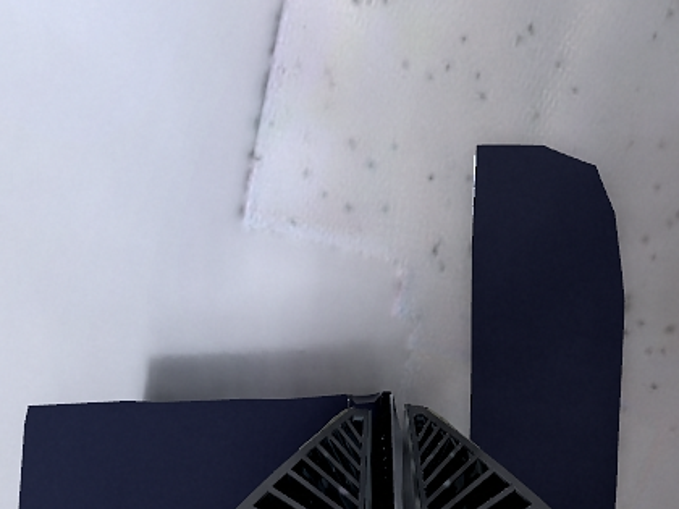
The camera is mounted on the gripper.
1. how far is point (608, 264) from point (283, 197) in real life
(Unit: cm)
12.0
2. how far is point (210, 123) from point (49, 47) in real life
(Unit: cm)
6.0
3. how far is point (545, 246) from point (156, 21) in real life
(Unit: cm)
15.7
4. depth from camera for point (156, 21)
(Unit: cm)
11.7
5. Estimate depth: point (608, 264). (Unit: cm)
10.9
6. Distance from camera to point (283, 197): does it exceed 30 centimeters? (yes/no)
no
